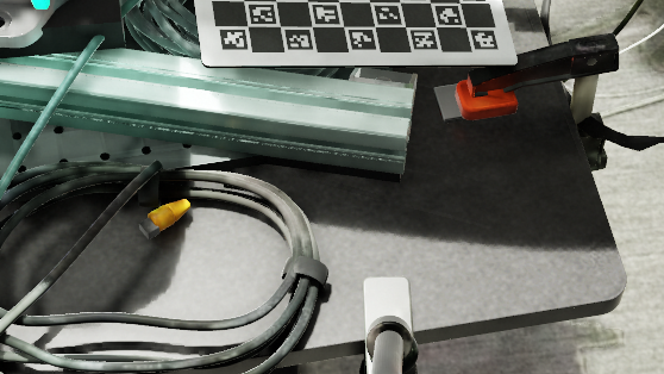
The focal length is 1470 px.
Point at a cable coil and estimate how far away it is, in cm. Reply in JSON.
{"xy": [295, 231], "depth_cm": 88.0}
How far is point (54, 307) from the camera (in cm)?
86.4
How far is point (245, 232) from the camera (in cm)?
90.1
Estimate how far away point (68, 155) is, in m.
0.91
